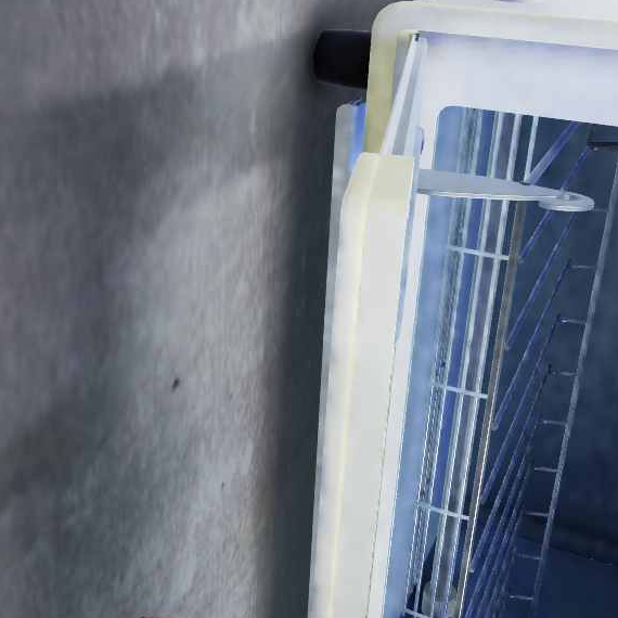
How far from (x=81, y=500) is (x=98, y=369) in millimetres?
31

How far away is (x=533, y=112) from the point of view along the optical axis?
0.817ft

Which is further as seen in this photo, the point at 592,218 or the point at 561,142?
the point at 592,218

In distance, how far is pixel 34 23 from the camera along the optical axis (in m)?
0.155

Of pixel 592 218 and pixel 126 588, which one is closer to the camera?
pixel 126 588

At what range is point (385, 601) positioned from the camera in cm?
33.7

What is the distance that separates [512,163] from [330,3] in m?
0.095

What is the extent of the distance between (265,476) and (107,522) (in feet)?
0.337

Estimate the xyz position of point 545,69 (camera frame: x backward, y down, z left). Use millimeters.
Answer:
(-244, -65, -65)

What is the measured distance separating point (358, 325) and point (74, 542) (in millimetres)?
129

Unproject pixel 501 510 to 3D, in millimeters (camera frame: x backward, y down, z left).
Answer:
(-500, 112, -107)

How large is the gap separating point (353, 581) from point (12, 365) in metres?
0.085

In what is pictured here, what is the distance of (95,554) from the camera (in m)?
0.214

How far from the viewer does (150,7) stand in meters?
0.187

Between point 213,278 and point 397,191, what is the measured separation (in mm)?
147

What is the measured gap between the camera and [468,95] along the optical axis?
10.01 inches

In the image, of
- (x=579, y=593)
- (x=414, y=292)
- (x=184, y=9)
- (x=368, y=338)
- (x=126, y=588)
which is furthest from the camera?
(x=579, y=593)

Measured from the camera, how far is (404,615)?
428 mm

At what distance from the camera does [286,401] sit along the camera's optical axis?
31.8 cm

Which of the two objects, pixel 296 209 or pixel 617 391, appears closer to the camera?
pixel 296 209

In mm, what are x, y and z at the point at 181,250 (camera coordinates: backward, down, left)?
(-222, -15, 32)

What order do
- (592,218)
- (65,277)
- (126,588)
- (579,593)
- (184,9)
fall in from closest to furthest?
(65,277)
(184,9)
(126,588)
(592,218)
(579,593)

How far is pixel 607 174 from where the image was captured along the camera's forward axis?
0.412m
